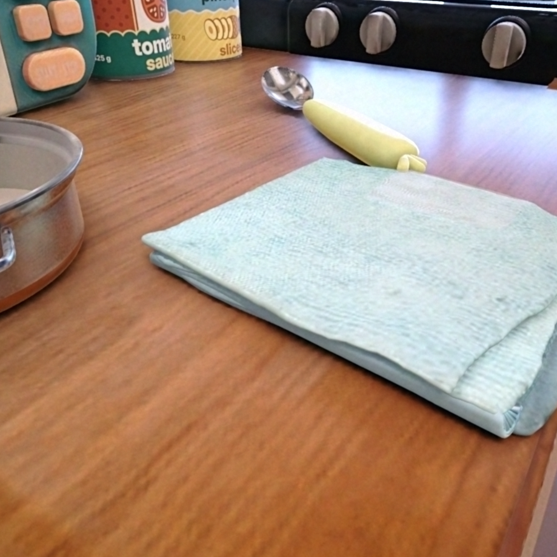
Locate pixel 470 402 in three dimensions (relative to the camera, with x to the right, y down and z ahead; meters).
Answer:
(0.038, 0.025, 0.107)

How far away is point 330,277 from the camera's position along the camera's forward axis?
14.7 cm

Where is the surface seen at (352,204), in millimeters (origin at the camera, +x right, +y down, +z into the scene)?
(26, -26, 186)

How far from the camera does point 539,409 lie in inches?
4.43

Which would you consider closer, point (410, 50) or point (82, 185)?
point (82, 185)

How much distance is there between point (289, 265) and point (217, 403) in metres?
0.048

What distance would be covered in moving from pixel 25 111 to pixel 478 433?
30.6 centimetres

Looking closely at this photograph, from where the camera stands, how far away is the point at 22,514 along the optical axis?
99 mm

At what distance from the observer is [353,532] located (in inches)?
3.68

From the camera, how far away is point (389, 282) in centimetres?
14.4

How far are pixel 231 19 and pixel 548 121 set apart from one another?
0.253 metres

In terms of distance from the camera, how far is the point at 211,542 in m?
0.093

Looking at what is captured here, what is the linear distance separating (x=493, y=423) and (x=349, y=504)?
0.107ft

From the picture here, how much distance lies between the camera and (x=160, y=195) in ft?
0.706

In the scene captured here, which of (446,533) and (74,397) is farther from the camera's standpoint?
(74,397)

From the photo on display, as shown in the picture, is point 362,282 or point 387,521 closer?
point 387,521

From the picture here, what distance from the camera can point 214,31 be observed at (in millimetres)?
414
